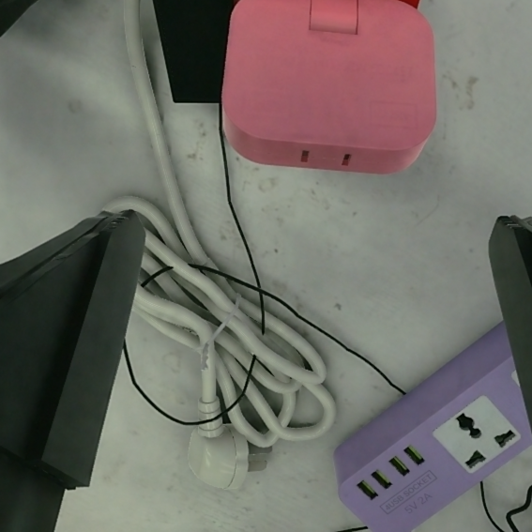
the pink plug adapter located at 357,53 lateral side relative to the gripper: right
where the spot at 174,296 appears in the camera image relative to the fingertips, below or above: below
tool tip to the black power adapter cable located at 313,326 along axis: 0.05 meters
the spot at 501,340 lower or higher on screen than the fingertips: lower
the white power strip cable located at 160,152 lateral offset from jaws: left 0.07 meters
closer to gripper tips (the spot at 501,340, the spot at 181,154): the spot at 181,154
